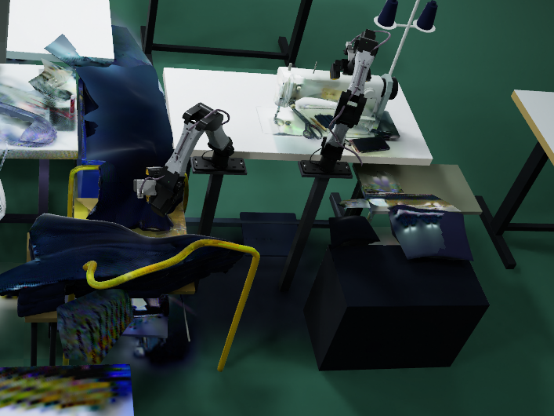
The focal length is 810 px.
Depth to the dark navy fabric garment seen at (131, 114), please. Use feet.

Close to 10.5 feet.

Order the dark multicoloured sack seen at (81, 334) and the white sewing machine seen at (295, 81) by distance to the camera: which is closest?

Pretty sure it's the dark multicoloured sack.

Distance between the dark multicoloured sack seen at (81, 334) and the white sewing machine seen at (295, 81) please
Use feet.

Roughly 4.3 feet in a straight line.

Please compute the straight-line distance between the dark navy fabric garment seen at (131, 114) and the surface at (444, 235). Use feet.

Just about 4.5 feet.

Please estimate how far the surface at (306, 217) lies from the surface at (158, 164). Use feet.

2.3 feet or so.

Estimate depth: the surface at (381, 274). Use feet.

Close to 10.8 feet.

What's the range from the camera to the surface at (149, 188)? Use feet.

9.3 feet.

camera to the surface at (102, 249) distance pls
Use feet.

Around 8.7 feet.

